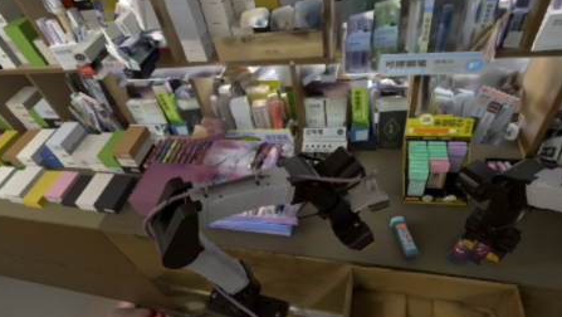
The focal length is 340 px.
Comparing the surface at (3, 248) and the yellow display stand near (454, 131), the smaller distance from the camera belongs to the yellow display stand near (454, 131).
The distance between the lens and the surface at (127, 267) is 134 cm.
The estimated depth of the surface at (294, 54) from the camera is 97 cm.
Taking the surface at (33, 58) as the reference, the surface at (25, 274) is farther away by 62 cm.
